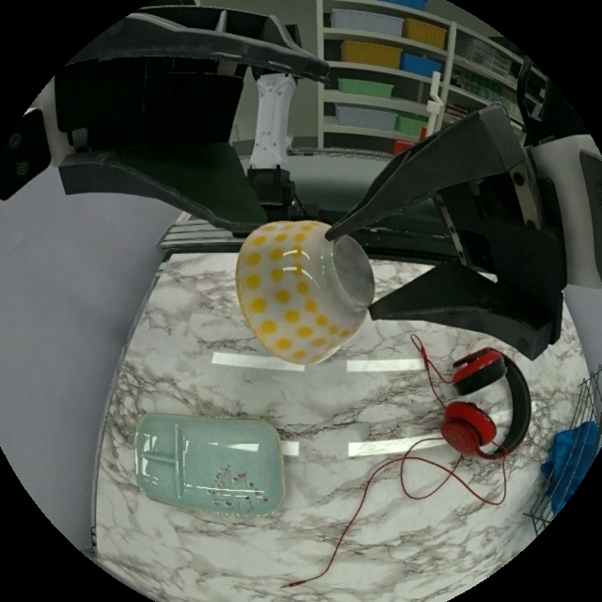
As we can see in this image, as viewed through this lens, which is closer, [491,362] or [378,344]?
[491,362]

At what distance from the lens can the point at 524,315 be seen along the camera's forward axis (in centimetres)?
7.2

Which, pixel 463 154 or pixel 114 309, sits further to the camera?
pixel 114 309

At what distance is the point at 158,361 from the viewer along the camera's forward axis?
1.083 feet

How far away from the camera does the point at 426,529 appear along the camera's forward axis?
0.17 metres

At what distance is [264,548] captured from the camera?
0.17m

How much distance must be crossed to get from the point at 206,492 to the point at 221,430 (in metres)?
0.10

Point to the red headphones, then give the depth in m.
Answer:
(496, 361), 0.219 m

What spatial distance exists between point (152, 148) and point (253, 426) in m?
0.30

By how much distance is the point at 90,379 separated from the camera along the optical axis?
11.34 inches

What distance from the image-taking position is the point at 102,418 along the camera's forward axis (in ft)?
0.98

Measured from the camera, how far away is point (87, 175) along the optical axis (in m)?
0.07

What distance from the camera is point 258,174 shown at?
360 millimetres

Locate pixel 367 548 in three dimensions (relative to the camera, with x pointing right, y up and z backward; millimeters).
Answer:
(87, -326, -166)

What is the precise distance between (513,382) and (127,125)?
544 mm

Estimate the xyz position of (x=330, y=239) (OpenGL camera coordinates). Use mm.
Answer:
(19, 39, -141)

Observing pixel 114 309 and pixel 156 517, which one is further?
pixel 114 309

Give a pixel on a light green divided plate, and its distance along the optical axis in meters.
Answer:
(229, 446), 0.252 meters

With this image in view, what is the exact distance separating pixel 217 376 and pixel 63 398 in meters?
0.30
